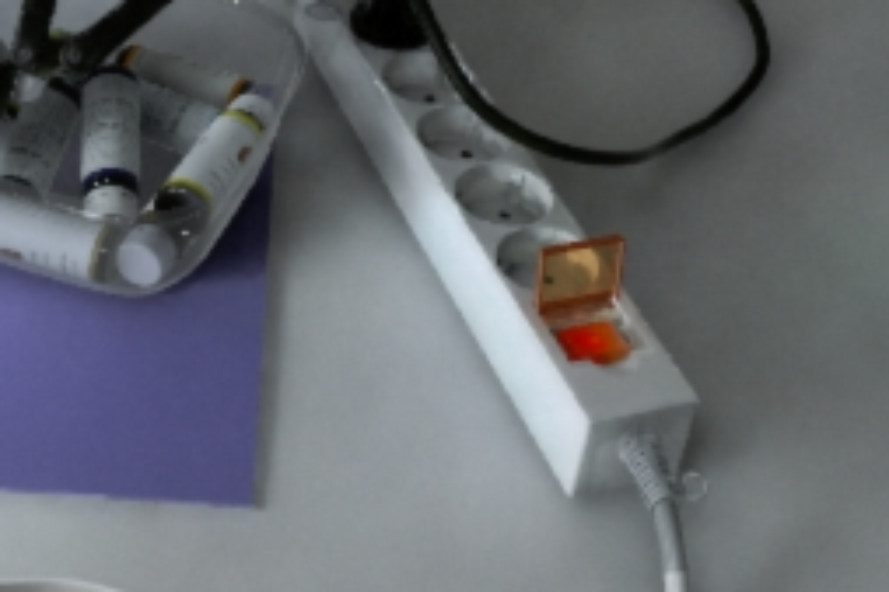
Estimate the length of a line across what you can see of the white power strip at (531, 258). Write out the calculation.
Real size ~ 5.8 cm
Edge pixels: (455, 303), (580, 230)
Size in pixels = sqrt((580 - 455)**2 + (303 - 230)**2) = 145 px
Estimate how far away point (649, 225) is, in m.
0.777
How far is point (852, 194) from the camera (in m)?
0.809
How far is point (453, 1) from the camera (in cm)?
91.0
